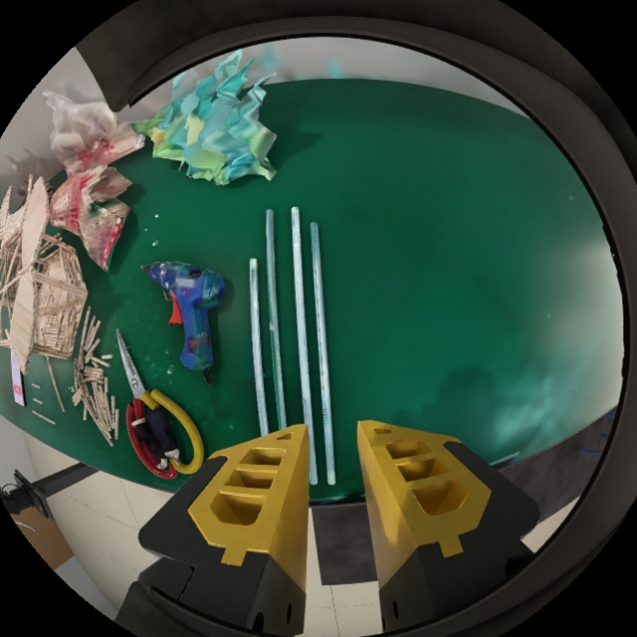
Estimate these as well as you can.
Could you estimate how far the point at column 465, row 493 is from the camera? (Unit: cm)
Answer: 3.7
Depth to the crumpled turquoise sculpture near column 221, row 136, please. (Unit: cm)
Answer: 22.3
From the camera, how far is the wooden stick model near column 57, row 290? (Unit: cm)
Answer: 26.3
